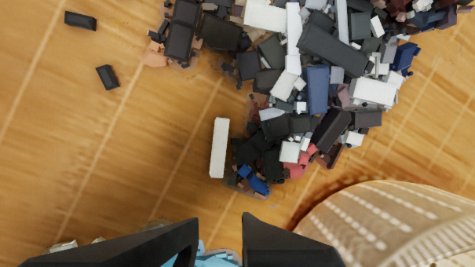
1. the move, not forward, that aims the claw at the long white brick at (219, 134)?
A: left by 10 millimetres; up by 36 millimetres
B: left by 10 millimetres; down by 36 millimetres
A
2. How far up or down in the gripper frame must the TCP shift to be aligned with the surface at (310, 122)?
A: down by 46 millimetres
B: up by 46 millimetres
B
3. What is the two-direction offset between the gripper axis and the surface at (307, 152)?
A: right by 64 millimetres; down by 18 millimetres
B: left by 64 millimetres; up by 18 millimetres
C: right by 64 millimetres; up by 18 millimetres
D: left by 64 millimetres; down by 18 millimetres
C
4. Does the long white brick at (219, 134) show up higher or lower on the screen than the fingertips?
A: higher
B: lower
A
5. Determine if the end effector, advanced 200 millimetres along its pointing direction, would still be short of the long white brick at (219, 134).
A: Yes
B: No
B
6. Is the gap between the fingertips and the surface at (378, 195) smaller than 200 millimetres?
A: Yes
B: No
A
